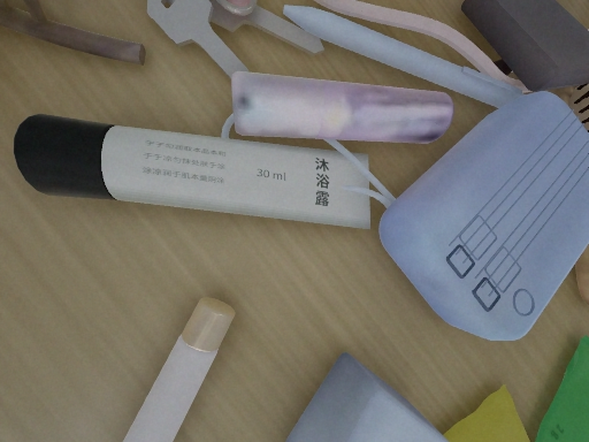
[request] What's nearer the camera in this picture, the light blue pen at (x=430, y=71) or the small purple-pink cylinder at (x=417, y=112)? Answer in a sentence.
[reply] Out of the light blue pen at (x=430, y=71) and the small purple-pink cylinder at (x=417, y=112), closest to the camera is the small purple-pink cylinder.
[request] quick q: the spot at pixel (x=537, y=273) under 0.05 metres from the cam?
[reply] nope
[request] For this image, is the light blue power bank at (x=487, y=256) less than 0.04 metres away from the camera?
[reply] nope
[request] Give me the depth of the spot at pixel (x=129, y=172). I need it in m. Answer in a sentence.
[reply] The distance between the camera and the spot at pixel (x=129, y=172) comes out to 0.061 metres.
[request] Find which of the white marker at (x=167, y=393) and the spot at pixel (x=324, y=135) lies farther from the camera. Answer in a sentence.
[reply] Between the white marker at (x=167, y=393) and the spot at pixel (x=324, y=135), the one lying at greater depth is the spot at pixel (x=324, y=135).
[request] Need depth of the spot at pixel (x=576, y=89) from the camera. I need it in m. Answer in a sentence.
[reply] The depth of the spot at pixel (x=576, y=89) is 0.117 metres.
